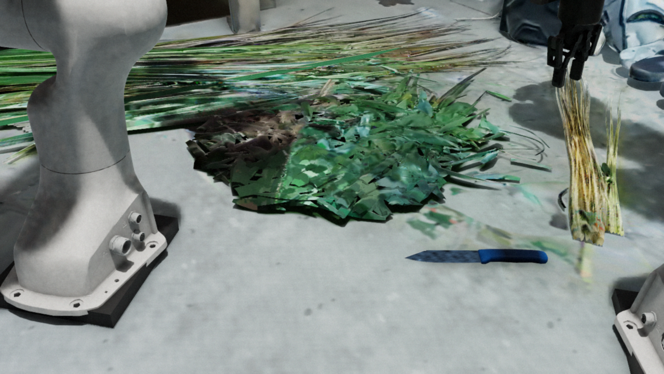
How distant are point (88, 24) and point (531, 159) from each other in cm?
78.2

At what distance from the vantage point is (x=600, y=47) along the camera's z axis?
1.53m

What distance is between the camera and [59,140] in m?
0.72

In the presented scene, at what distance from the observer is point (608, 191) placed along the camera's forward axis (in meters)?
1.03

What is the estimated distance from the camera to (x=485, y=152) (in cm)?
110.2

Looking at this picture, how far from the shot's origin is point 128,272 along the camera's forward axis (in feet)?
2.62

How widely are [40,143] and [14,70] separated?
60.7cm

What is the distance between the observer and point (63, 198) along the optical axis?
75.8 centimetres

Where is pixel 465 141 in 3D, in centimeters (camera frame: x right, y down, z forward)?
(25.0, -8.5, 114.9)

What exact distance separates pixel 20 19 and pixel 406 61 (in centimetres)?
96.8

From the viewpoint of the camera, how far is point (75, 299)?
2.472ft

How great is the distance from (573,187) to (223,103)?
2.257ft

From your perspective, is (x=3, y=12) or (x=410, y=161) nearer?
(x=3, y=12)

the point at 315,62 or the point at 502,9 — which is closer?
the point at 315,62

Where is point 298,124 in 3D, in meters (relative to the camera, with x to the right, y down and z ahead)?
(-0.063, -0.115, 1.143)

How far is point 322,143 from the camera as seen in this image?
1.09m

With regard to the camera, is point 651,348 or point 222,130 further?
point 222,130
